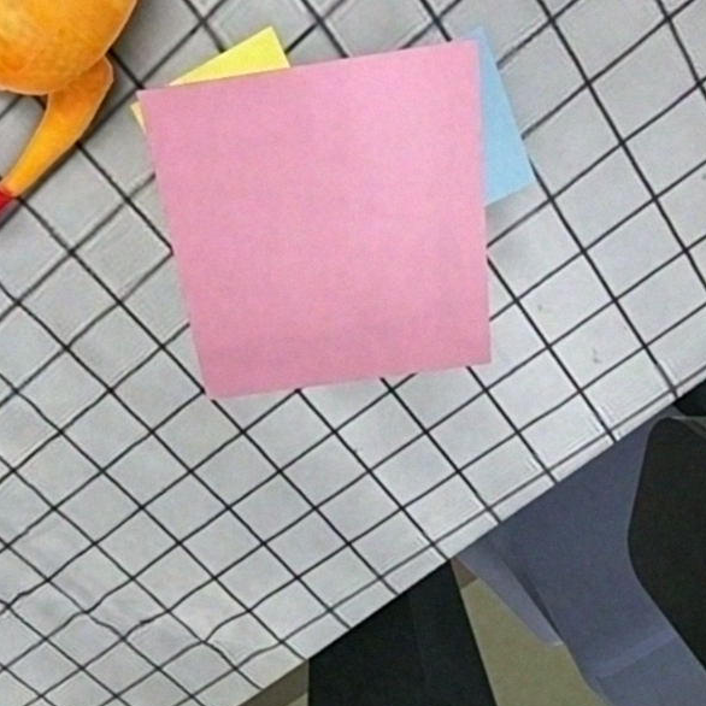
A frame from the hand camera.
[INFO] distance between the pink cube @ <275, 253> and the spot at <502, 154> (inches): 7
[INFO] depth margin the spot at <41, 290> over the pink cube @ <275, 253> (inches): 8
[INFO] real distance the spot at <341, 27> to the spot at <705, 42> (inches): 8
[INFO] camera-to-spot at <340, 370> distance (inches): 5
